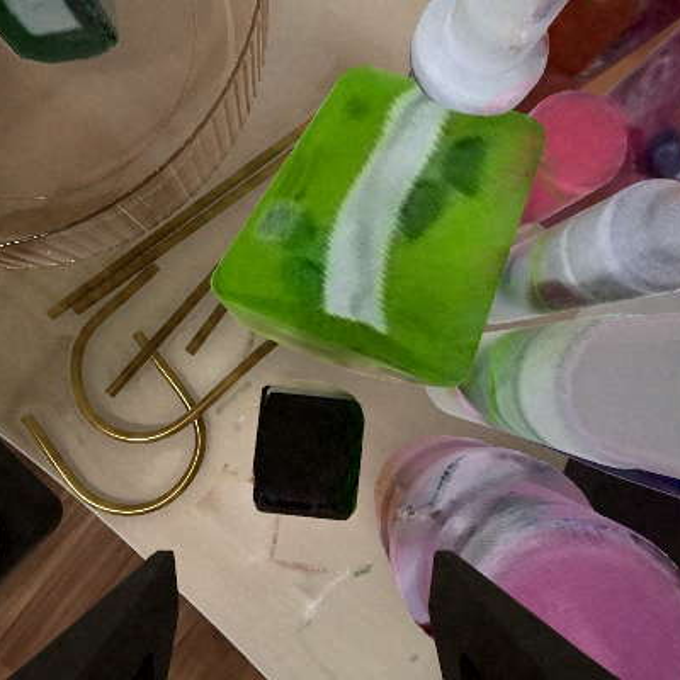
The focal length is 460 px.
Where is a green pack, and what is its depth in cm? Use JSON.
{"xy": [424, 252], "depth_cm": 13.9}
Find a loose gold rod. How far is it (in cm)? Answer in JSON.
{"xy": [189, 301], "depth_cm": 22.1}
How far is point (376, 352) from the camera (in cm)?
14.3
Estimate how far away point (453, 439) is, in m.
0.20
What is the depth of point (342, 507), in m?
0.12
